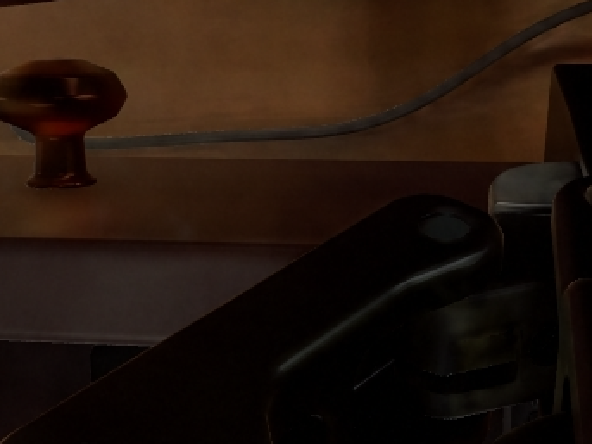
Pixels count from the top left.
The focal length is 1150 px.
(1) Looking at this photo, what's the depth of the spot at pixel (166, 107)? Answer in a sentence.
Solution: The camera is separated from the spot at pixel (166, 107) by 32.2 inches.
(2) Depth reading at the spot at pixel (154, 52)? Answer in a sentence.
Solution: The camera is separated from the spot at pixel (154, 52) by 32.0 inches.
(3) Between the spot at pixel (166, 107) and the spot at pixel (251, 182), how far is it? Answer in a sentence.
Solution: The spot at pixel (251, 182) and the spot at pixel (166, 107) sit about 23.6 inches from each other.
(4) Tell me the distance from the viewpoint to the spot at pixel (135, 154). Answer in a sentence.
Solution: The distance from the camera to the spot at pixel (135, 154) is 32.6 inches.
(5) Distance from camera to the spot at pixel (352, 367): does it exceed 9.4 inches?
Solution: No
(6) what's the real distance the spot at pixel (349, 0) to the spot at pixel (135, 154)
Answer in a sentence.
Solution: Taking depth into account, the spot at pixel (349, 0) and the spot at pixel (135, 154) are 7.5 inches apart.
